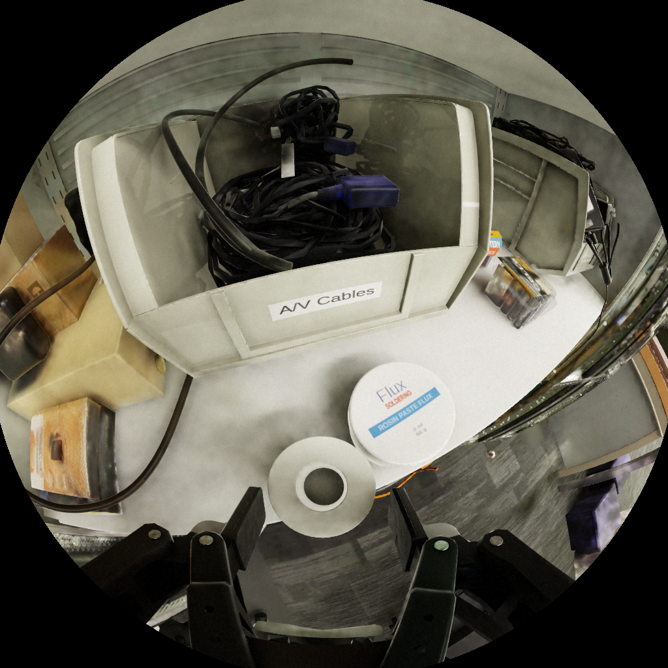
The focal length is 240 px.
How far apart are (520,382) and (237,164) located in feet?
1.297

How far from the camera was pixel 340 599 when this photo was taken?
23.61 inches

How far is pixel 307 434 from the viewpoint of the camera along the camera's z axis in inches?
5.80

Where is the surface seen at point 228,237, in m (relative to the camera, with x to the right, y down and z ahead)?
(-0.052, -0.047, 0.102)

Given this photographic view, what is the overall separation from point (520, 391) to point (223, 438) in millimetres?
241

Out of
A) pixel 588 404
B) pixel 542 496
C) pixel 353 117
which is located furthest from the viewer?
pixel 542 496

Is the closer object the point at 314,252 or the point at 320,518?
the point at 320,518

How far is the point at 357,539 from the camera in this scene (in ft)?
2.634

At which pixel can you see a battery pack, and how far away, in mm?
[516,302], 188 mm

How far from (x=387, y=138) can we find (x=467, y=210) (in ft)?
0.342

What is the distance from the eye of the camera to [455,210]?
0.115 meters

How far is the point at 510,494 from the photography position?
84.3cm

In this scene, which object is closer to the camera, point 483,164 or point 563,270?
point 483,164

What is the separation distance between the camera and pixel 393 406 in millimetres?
126

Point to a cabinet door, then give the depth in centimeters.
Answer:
[554,400], 48.5 centimeters

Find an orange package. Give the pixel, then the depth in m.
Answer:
[79, 411], 0.103 m

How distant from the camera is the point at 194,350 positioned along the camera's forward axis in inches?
4.72

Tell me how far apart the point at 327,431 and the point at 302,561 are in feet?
3.767

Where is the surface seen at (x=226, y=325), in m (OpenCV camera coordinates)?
(-0.054, -0.004, 0.112)

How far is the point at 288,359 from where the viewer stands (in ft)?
0.597
